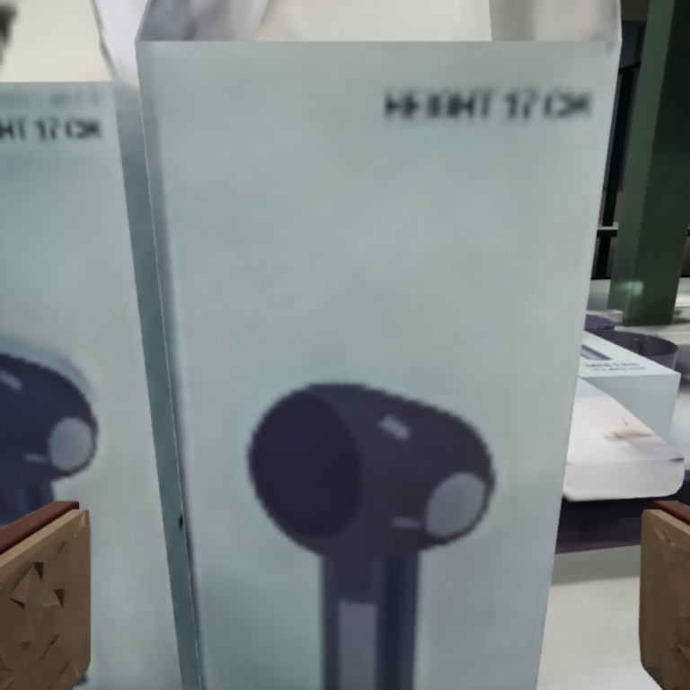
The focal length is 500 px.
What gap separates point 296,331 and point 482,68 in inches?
1.87

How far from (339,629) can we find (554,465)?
2.06 inches

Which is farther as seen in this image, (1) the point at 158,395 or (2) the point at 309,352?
(1) the point at 158,395

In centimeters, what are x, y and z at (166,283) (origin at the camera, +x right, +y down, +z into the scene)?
(-2.8, -1.0, 8.0)

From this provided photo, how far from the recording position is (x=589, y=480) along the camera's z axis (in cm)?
23.2

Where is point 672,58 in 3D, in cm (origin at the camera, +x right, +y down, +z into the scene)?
(37.5, -32.8, 57.5)

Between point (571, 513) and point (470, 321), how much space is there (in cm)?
21.6

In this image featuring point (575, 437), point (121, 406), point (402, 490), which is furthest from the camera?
point (575, 437)

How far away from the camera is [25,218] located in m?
0.10

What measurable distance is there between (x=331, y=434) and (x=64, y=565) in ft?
0.14

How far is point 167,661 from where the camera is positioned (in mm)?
131

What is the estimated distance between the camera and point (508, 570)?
0.312 ft

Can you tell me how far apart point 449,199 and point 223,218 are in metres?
0.04

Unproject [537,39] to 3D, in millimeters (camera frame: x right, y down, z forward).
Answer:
(37, -59, 97)

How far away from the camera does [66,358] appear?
0.358 ft

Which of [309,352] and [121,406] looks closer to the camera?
[309,352]

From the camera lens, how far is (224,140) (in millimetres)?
74

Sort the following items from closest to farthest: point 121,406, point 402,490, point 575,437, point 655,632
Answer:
1. point 655,632
2. point 402,490
3. point 121,406
4. point 575,437

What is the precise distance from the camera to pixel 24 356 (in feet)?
0.36

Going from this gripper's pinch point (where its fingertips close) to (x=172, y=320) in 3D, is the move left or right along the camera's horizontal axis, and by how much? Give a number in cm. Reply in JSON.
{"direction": "left", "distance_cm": 3.1}

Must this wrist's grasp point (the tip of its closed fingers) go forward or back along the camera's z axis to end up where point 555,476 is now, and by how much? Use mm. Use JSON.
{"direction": "forward", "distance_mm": 19}

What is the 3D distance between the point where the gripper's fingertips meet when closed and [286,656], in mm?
44

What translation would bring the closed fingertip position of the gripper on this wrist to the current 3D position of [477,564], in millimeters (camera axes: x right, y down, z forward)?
(22, 8, 24)

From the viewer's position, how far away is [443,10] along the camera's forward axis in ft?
0.41

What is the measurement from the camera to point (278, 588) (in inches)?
3.78

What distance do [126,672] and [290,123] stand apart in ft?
0.47
